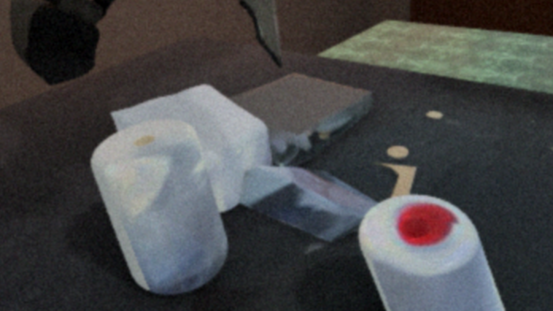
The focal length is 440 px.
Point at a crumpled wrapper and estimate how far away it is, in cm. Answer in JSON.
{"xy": [309, 211], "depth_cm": 28.9}
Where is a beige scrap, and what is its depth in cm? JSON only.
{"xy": [402, 172], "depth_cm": 33.6}
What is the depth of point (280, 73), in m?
0.539
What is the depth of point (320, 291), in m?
0.246
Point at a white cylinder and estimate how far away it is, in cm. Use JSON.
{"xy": [148, 188], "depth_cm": 23.0}
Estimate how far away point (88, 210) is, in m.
0.326
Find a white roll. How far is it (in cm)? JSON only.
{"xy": [439, 264], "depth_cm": 18.1}
